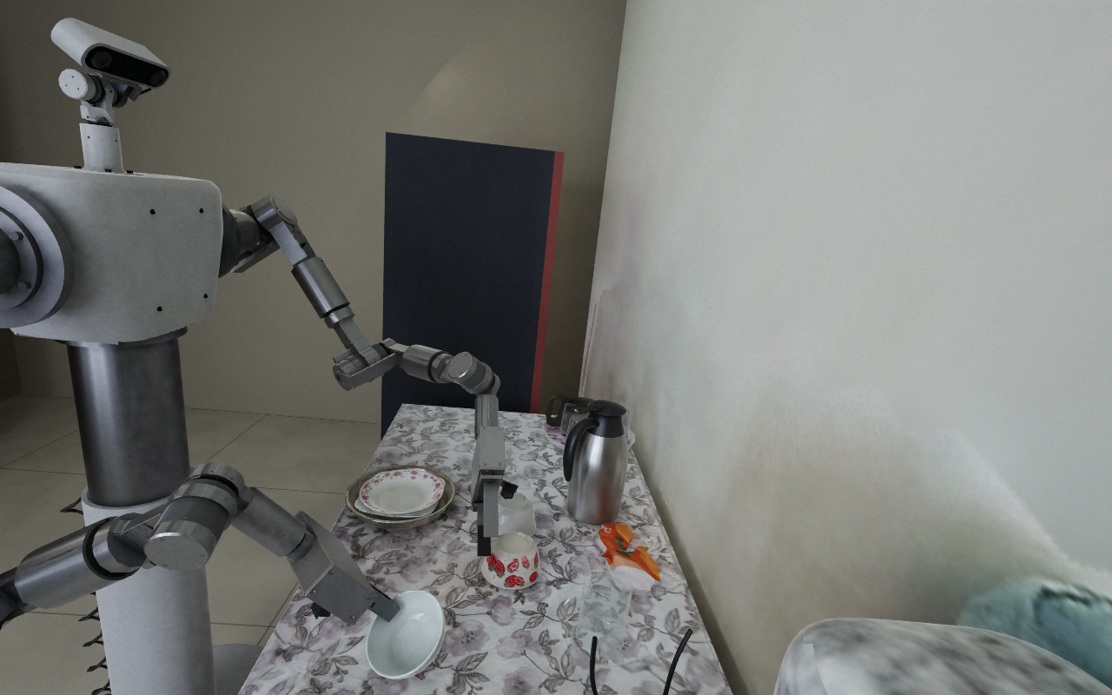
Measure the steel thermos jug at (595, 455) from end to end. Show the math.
True span ≈ 25.0 cm
Opposite edges: (595, 418), (595, 525)
Span in the image = 525 - 418 = 107 px
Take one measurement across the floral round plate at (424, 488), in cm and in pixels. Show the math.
True span ≈ 18.2 cm
Opposite edges: (359, 491), (443, 491)
Span in the image = 443 - 359 = 84 px
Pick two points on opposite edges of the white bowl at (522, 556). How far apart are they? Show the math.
True span ≈ 10.7 cm
Opposite edges: (511, 531), (511, 589)
Span in the image = 589 - 531 = 58 px
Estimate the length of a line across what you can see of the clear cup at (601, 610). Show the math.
True span ≈ 10.9 cm
Opposite edges: (560, 604), (627, 615)
Span in the image = √((627 - 560)² + (615 - 604)²) = 68 px
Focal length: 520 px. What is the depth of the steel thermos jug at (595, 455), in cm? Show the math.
Distance = focal length × true span / span in the image = 520 × 25.0 / 107 = 121.5 cm
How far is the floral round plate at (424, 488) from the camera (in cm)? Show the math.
Distance = focal length × true span / span in the image = 520 × 18.2 / 84 = 112.7 cm
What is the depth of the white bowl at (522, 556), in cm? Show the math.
Distance = focal length × true span / span in the image = 520 × 10.7 / 58 = 95.9 cm
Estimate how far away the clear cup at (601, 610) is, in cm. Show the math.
Distance = focal length × true span / span in the image = 520 × 10.9 / 68 = 83.4 cm
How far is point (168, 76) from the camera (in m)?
0.801
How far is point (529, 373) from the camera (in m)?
1.869
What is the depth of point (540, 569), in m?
1.002
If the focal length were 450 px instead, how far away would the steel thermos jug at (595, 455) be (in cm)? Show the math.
Distance = focal length × true span / span in the image = 450 × 25.0 / 107 = 105.1 cm
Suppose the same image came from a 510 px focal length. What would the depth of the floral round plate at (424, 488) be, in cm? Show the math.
Distance = focal length × true span / span in the image = 510 × 18.2 / 84 = 110.5 cm
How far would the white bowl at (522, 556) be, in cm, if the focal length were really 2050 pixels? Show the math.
Distance = focal length × true span / span in the image = 2050 × 10.7 / 58 = 378.2 cm
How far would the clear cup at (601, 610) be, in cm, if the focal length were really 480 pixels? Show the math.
Distance = focal length × true span / span in the image = 480 × 10.9 / 68 = 76.9 cm
